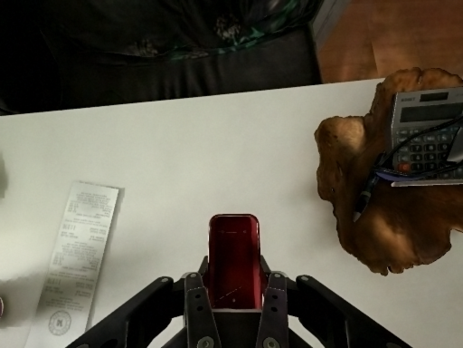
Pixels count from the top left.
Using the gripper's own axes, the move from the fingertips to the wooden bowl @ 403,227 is 23.2 centimetres to the right, 3.0 centimetres up and 3.7 centimetres forward.
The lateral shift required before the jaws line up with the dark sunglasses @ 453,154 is 31.4 centimetres to the right.
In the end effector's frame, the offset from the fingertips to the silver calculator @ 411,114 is 26.8 centimetres to the right, 19.3 centimetres up and 3.4 centimetres forward.
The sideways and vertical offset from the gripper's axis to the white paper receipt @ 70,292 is 24.5 centimetres to the left and 7.2 centimetres down.
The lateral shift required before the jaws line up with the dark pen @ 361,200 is 18.8 centimetres to the right.
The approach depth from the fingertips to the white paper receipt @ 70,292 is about 7.3 centimetres.
